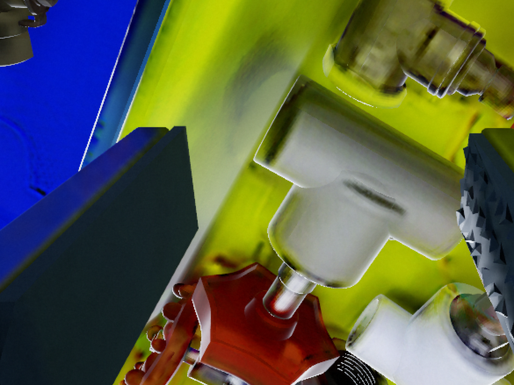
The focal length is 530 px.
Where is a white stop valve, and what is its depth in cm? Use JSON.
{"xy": [469, 371], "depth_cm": 18.3}
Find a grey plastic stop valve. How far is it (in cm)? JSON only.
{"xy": [335, 238], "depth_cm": 16.9}
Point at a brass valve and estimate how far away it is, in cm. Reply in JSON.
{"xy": [412, 27], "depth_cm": 14.5}
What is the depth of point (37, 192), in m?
0.243
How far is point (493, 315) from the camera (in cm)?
18.1
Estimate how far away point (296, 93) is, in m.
0.160
